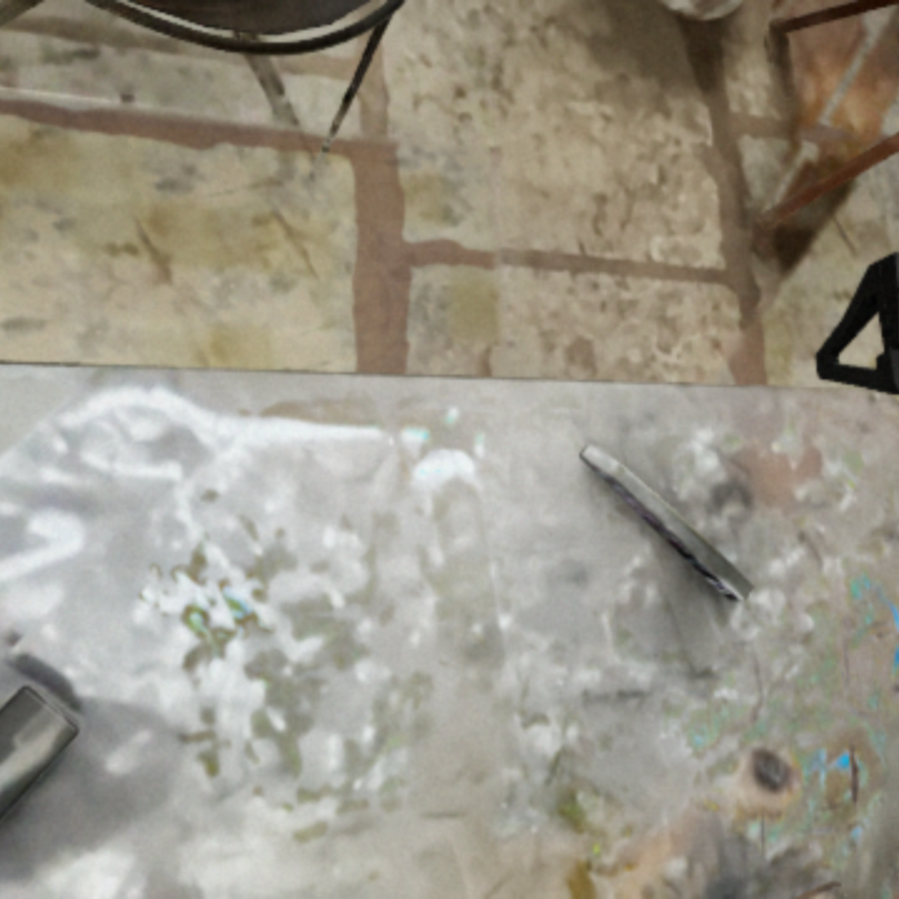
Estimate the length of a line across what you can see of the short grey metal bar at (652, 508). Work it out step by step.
True size ≈ 14.7 cm
Opposite edges: (586, 446), (746, 596)
Size in pixels = √((746 - 586)² + (596 - 446)²) = 219 px
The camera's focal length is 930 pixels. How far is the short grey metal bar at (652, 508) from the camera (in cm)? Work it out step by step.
Depth = focal length × true size / size in pixels = 930 × 14.7 / 219 = 62.4 cm
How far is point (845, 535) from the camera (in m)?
0.678
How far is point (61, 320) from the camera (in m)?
1.272
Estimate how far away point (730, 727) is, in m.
0.617
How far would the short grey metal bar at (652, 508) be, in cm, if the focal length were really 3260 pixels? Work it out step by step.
Depth = focal length × true size / size in pixels = 3260 × 14.7 / 219 = 218.8 cm
